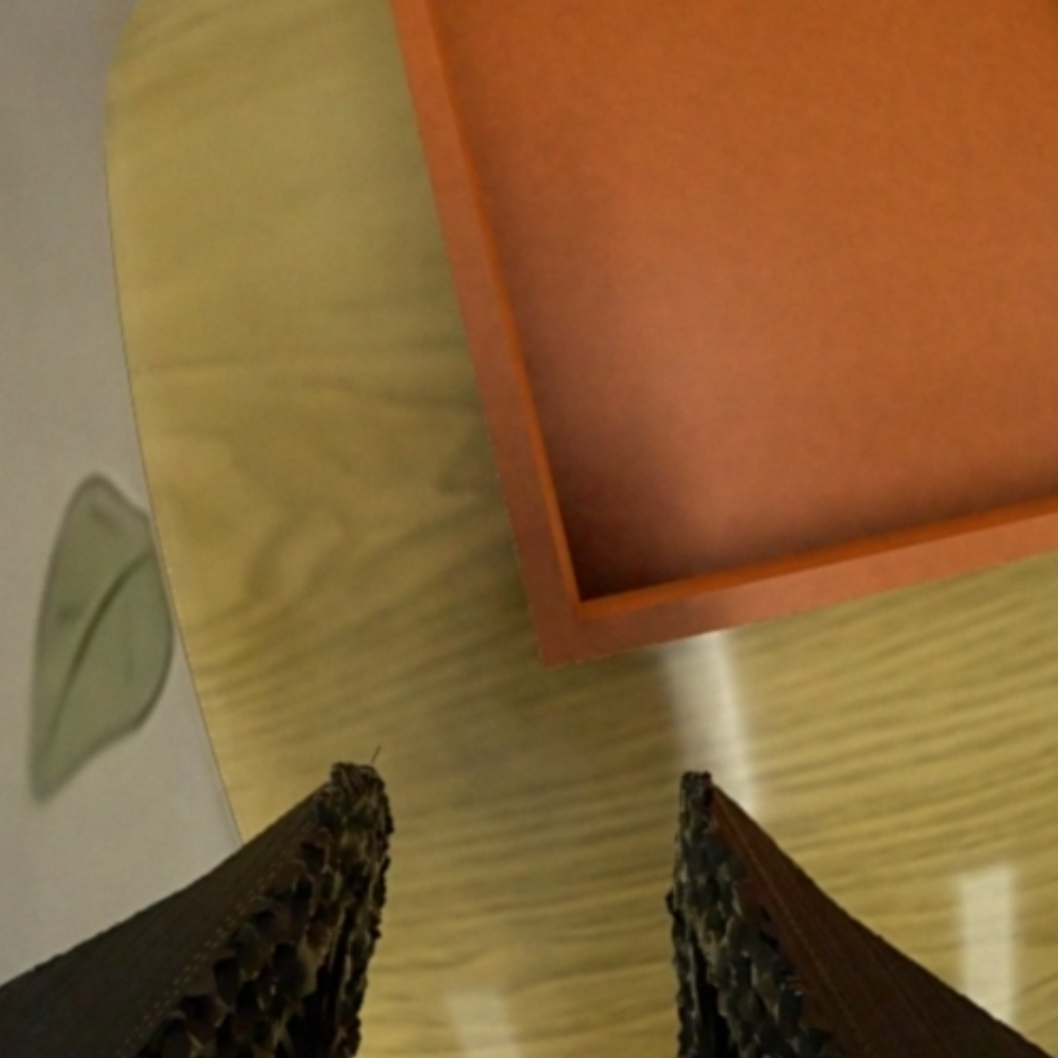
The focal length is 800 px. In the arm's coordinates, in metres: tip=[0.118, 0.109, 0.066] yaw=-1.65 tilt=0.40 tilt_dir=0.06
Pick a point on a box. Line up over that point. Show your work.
Box: pixel (999, 275)
Spot straight below the gripper: (569, 662)
Error right in the picture ≈ 0.111 m
Error up in the picture ≈ 0.106 m
Picture right, in the arm's axes = (cos(yaw), sin(yaw)) = (cos(-1.65), sin(-1.65)) = (-0.079, -0.997)
Picture up, in the arm's axes = (-sin(yaw), cos(yaw)) = (0.997, -0.079)
Move = error right × picture right + error up × picture up = 0.111 × (-0.079, -0.997) + 0.106 × (0.997, -0.079) = (0.097, -0.119) m
Target = tip + move = (0.118, 0.109) + (0.097, -0.119) = (0.215, -0.010) m
Distance to move = √(0.097² + (-0.119)²) = 0.154 m
Lined up before moving (within 0.02 m)? 0.154 ≥ 0.02, so no
